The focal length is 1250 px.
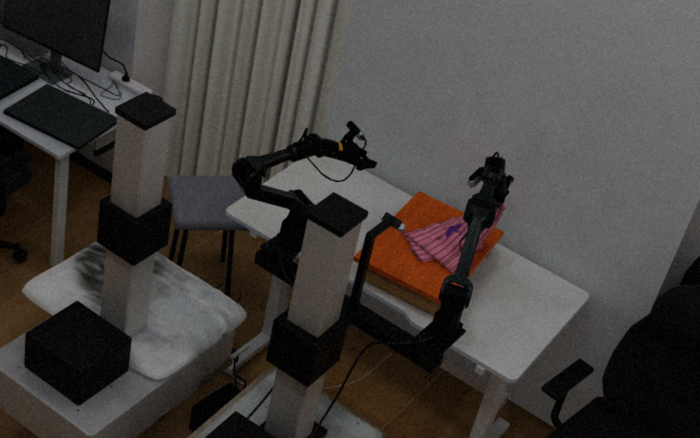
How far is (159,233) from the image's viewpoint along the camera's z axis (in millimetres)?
4101

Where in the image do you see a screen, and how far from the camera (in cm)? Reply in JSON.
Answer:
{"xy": [53, 21], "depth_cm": 513.0}

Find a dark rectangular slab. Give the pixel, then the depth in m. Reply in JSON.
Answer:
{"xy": [81, 120], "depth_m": 5.017}

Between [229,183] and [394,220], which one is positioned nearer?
[394,220]

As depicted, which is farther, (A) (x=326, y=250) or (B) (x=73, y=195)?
(B) (x=73, y=195)

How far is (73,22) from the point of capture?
508.4cm

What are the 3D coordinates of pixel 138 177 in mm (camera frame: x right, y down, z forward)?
(-660, -128, 3895)

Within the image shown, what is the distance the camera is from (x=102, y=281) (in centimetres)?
456.4

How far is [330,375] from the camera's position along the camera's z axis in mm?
5036

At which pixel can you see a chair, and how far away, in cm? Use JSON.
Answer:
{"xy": [650, 373], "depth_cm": 440.5}

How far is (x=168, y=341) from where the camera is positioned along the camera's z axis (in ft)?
14.305

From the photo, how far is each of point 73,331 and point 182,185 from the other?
110.9cm

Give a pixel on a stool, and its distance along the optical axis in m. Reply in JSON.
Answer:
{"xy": [211, 200], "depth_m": 5.084}

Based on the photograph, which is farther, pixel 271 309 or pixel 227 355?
pixel 271 309

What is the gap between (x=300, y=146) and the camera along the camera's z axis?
3955 millimetres

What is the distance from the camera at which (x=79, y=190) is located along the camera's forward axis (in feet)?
18.614

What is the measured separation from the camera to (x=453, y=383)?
512.8cm

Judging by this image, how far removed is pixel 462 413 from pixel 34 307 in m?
1.769

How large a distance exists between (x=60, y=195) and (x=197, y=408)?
3.538 feet

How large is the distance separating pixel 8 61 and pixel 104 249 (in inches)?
41.98

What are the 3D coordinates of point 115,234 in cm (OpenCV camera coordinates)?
(-76.0, 5.0, 405.1)
